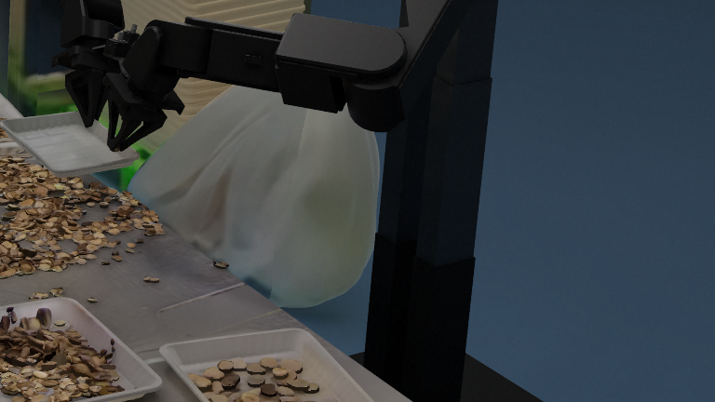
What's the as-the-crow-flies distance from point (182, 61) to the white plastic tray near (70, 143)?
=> 1.0 feet.
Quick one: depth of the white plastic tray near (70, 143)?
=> 12.9 feet.
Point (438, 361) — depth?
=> 14.1 feet.
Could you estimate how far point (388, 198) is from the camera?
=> 14.0 feet.
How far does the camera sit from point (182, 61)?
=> 12.1 feet.
